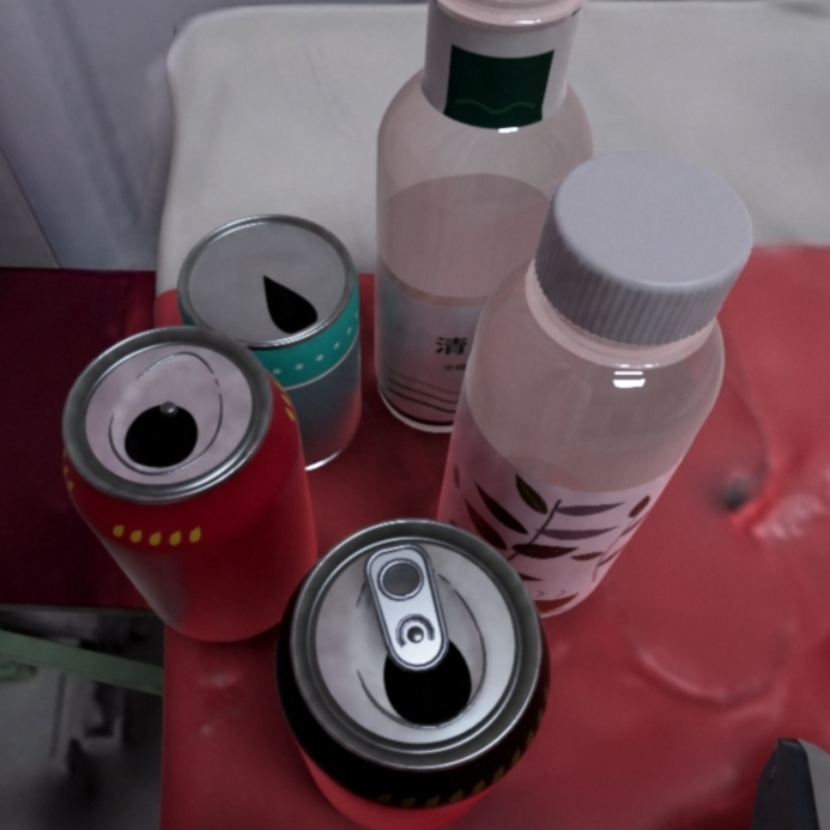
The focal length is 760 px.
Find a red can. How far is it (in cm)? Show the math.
Position in the image: (359, 646)
Edges: (347, 536), (478, 799)
Span in pixels = √((478 - 347)² + (799 - 536)²) = 294 px
Actual span ≈ 6.5 cm
Depth = focal length · actual span / span in pixels = 760 · 6.5 / 294 = 16.8 cm
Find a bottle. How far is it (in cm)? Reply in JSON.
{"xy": [527, 413], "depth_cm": 18.1}
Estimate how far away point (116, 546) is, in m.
0.210
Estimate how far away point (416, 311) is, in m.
0.263
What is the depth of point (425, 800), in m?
0.167
